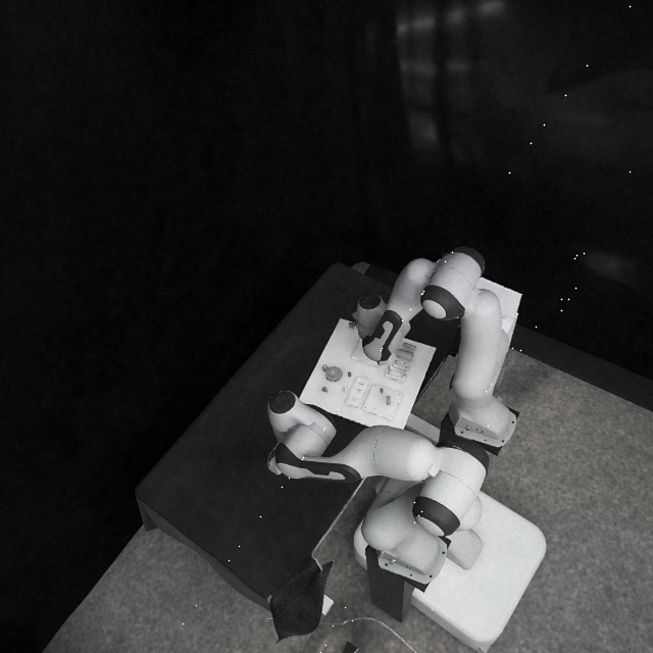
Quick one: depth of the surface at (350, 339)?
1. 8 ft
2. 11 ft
1. 8 ft
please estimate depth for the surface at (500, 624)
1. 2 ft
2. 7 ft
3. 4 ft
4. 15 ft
2. 7 ft
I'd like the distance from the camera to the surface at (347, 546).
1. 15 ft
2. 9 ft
2. 9 ft
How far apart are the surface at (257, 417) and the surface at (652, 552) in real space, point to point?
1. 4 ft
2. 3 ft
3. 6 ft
3. 6 ft
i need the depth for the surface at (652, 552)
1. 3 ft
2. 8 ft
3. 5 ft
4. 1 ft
2. 8 ft
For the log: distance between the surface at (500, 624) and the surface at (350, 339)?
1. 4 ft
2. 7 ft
1. 4 ft
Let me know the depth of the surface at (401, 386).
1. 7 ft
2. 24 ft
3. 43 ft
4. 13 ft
1. 7 ft
